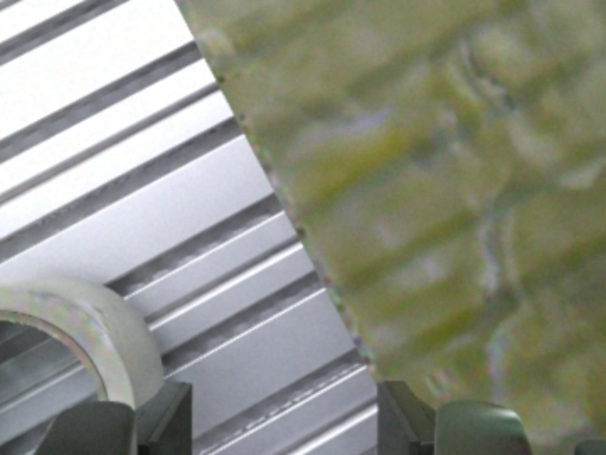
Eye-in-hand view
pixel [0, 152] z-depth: 265 millimetres
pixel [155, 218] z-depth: 258 millimetres
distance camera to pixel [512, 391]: 268 millimetres
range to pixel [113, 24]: 257 millimetres
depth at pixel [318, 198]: 262 millimetres
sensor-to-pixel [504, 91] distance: 269 millimetres
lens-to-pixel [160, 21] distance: 259 millimetres
